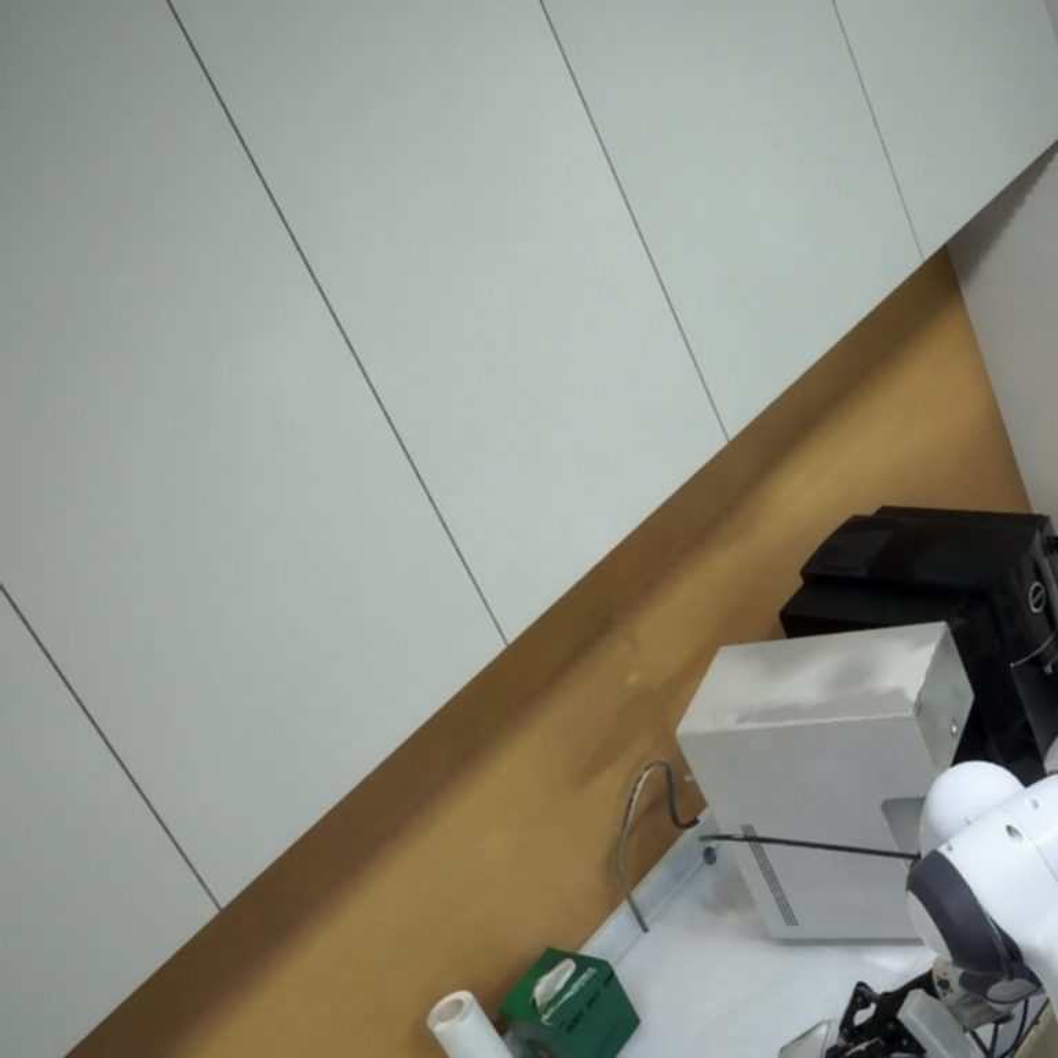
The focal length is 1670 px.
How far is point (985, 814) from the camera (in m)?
1.415
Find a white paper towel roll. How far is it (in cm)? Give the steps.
Location: (449, 1027)
Edge pixels: (444, 1049), (488, 1020)
Apparent size = √((488 − 444)² + (1049 − 1020)²) = 53 px
Real size ≈ 6.3 cm
Distance from the camera = focal length × real size ÷ apparent size = 1670 × 6.3 ÷ 53 = 198.5 cm
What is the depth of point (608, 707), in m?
2.363
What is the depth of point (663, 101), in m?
1.940
